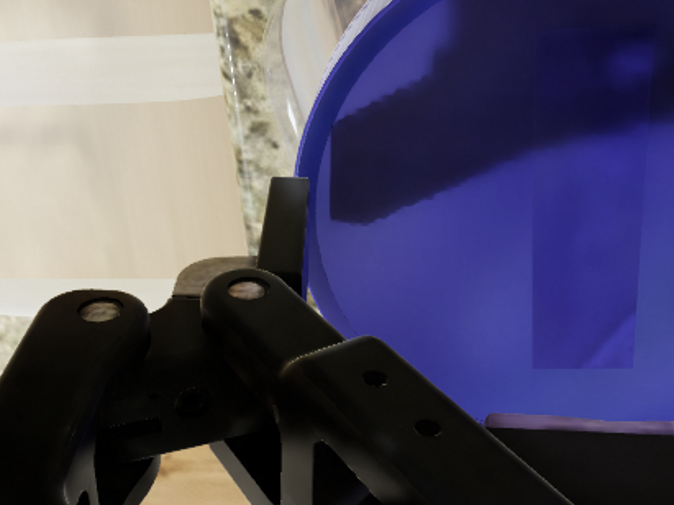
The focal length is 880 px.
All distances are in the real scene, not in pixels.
The direct distance between the point at (141, 386) and the point at (214, 481) works out to 173.6cm.
The direct distance between the point at (71, 412) and the point at (202, 153) works out to 37.5cm.
The direct distance between the point at (207, 499) and the point at (538, 432) works out to 179.6cm.
The camera sees the point at (207, 499) at a depth of 180.5cm.
The range from the camera to the point at (622, 256) is 17.3cm.
Seen from the camera, the point at (141, 386) lies at a depth of 11.4cm.
